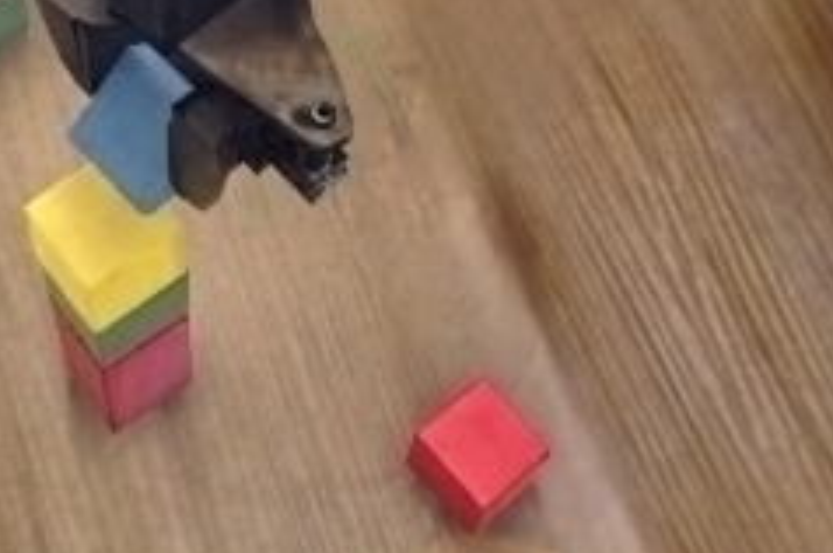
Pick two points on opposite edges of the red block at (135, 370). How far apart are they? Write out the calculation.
True span ≈ 3.9 cm
Opposite edges: (66, 362), (191, 378)
Apparent span = √((191 − 66)² + (378 − 362)²) = 126 px
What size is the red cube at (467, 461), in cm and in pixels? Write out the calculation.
True span ≈ 3.7 cm
Opposite edges: (434, 493), (521, 413)
Apparent span = √((521 − 434)² + (493 − 413)²) = 118 px
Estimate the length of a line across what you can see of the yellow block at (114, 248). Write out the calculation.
True span ≈ 3.9 cm
Opposite edges: (65, 178), (148, 297)
Apparent span = √((148 − 65)² + (297 − 178)²) = 145 px
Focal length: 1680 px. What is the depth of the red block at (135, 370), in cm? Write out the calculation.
Distance = focal length × true span / apparent span = 1680 × 3.9 / 126 = 52.0 cm
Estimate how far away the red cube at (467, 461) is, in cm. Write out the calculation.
Distance = focal length × true span / apparent span = 1680 × 3.7 / 118 = 52.7 cm
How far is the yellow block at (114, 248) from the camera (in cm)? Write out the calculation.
Distance = focal length × true span / apparent span = 1680 × 3.9 / 145 = 45.2 cm
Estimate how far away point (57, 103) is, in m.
0.569
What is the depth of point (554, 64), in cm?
59.6
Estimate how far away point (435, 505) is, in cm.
51.5
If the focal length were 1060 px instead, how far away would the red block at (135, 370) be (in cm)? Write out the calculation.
Distance = focal length × true span / apparent span = 1060 × 3.9 / 126 = 32.8 cm
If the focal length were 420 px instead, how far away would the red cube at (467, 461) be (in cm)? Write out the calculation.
Distance = focal length × true span / apparent span = 420 × 3.7 / 118 = 13.2 cm
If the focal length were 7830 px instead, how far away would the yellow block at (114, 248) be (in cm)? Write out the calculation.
Distance = focal length × true span / apparent span = 7830 × 3.9 / 145 = 210.6 cm
